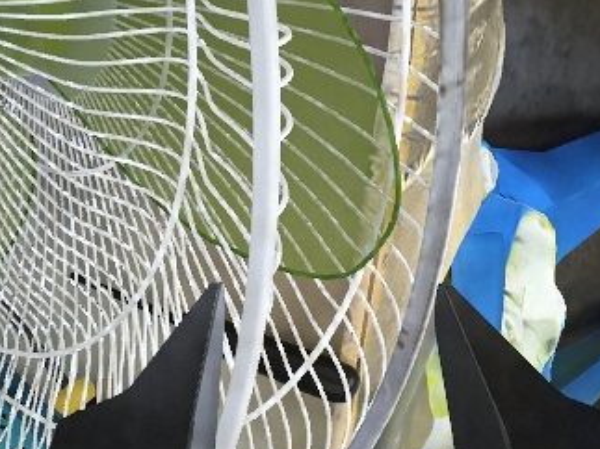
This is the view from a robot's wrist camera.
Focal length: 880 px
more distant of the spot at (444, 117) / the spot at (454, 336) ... The spot at (444, 117)
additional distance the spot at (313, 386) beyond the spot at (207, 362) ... 9.5 in
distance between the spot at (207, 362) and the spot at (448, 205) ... 3.7 in
